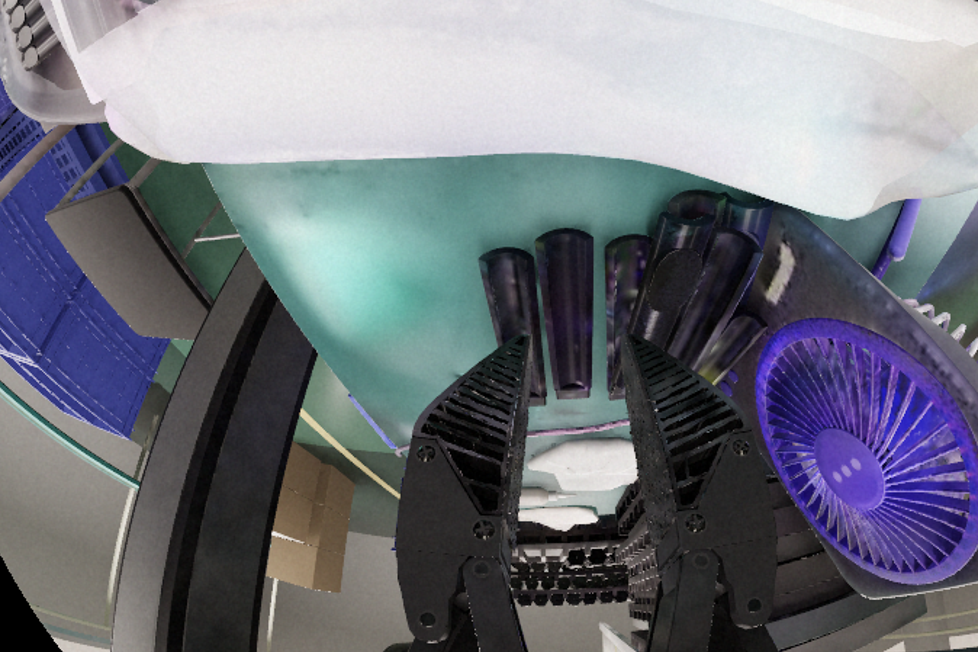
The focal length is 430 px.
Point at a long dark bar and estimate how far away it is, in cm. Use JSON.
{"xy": [572, 326], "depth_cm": 20.4}
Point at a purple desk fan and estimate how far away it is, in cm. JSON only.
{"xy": [864, 468], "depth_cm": 12.8}
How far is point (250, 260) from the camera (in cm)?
46.7
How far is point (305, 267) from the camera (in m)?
0.179
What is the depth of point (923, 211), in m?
0.158
